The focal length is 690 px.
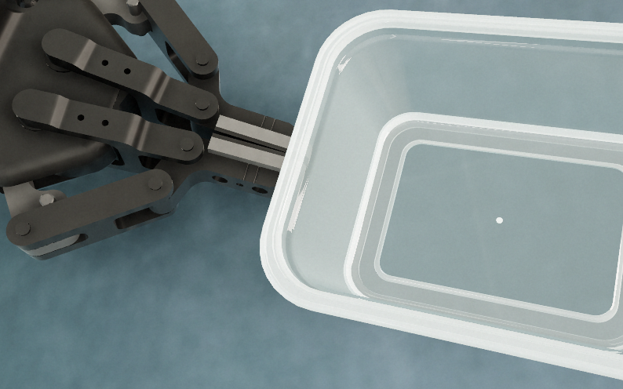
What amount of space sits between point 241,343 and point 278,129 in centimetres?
8.8

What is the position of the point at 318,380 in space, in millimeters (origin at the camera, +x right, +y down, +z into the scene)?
(3, 72, 269)

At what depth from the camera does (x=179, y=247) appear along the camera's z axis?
12.21 inches

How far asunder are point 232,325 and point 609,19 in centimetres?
20.6

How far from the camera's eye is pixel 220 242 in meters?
0.30

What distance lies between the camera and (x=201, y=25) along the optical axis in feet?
1.18

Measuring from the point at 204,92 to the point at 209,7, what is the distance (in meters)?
0.11

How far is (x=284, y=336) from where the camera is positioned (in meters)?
0.28

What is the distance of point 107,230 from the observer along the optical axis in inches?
10.37

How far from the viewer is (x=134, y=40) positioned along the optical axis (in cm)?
36.7

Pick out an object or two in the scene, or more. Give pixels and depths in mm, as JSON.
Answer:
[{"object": "clear plastic container", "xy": [557, 145], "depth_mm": 276}]

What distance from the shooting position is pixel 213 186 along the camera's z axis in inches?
12.50

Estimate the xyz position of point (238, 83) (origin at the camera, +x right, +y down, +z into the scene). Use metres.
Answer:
(-0.035, -0.054, 0.336)

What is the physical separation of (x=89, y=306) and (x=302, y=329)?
3.96 inches

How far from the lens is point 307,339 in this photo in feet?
0.91
